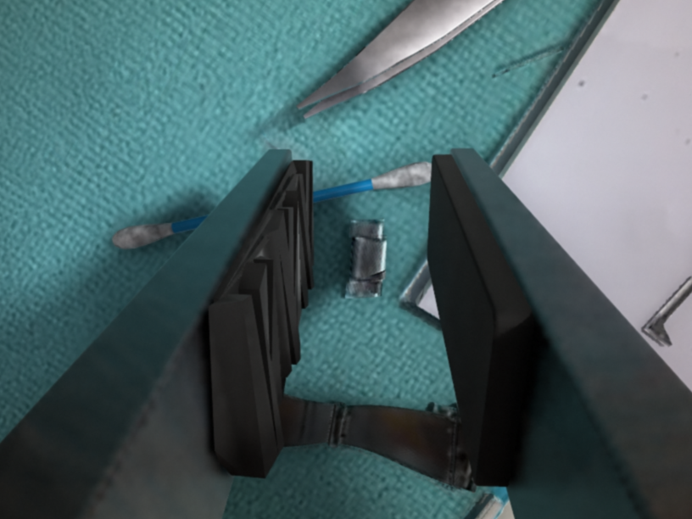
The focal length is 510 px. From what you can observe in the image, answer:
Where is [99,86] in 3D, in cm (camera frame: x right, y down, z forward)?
(-5.6, -3.9, 11.7)

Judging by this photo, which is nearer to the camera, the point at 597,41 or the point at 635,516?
the point at 635,516

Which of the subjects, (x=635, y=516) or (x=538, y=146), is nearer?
(x=635, y=516)

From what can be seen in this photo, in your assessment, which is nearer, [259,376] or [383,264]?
[259,376]

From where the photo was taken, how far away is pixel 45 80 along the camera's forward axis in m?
0.117

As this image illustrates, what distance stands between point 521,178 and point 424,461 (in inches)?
2.76

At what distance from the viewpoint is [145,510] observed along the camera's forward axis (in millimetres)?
31

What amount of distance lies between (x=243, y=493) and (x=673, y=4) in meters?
0.146

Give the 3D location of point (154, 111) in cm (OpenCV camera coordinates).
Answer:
(-4.4, -3.4, 11.7)

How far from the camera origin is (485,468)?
4.6 centimetres

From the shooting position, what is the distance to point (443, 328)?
68 millimetres

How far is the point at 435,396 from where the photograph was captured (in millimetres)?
124

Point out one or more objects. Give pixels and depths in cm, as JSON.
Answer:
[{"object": "blue cotton swab", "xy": [420, 171], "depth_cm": 11.1}, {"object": "silver end link", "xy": [366, 230], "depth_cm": 11.6}]

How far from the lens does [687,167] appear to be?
10.6 centimetres

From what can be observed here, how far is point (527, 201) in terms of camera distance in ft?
0.357

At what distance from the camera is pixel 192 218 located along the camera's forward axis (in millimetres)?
121

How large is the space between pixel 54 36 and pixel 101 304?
6.2 cm
